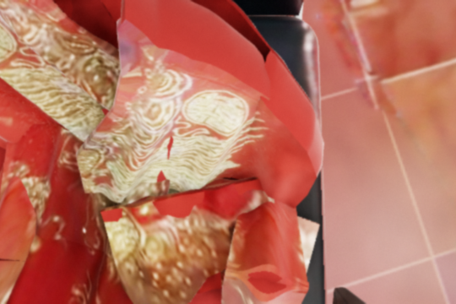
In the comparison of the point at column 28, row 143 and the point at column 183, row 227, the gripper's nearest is the point at column 183, row 227.
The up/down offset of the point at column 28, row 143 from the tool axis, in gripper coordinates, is 5.1cm down.
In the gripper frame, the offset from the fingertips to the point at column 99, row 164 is 11.1cm left, 5.1cm down and 22.6cm forward.
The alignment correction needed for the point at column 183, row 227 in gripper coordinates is 4.8cm left and 12.4cm down.
